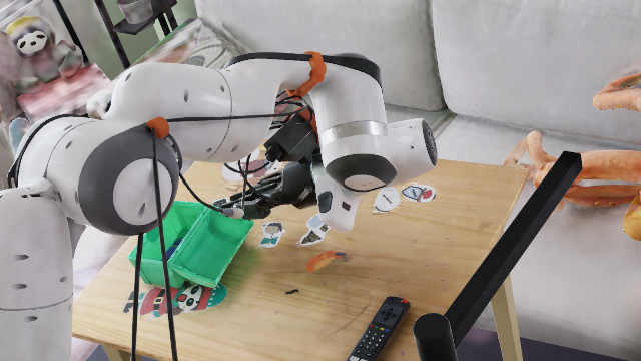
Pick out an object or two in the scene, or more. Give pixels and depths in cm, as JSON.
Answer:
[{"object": "black remote control", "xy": [383, 332], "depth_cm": 122.7}, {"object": "plush sloth", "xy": [42, 65], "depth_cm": 283.3}]

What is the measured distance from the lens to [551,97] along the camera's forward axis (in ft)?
7.423

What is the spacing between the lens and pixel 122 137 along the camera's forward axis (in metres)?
0.923

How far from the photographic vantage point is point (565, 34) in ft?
7.076

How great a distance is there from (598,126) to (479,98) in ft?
1.061

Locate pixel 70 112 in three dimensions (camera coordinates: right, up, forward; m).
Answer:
(-0.731, 0.198, 2.685)

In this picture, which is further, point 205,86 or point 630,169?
point 630,169

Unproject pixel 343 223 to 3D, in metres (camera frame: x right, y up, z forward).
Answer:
(0.033, -0.062, 1.329)

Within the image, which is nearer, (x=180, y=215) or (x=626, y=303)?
(x=180, y=215)

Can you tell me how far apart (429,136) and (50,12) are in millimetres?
2200

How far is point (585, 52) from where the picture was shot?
2.147 meters

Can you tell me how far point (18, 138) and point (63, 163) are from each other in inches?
59.28

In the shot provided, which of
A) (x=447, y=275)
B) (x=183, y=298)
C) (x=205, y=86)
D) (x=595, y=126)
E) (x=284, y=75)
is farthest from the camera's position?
(x=595, y=126)

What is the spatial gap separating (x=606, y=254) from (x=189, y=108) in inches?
49.55

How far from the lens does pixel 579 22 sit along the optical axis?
2.128 meters

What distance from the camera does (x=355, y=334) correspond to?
1.258 meters

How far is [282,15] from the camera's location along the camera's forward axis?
2703mm

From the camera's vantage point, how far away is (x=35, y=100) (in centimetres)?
278.6
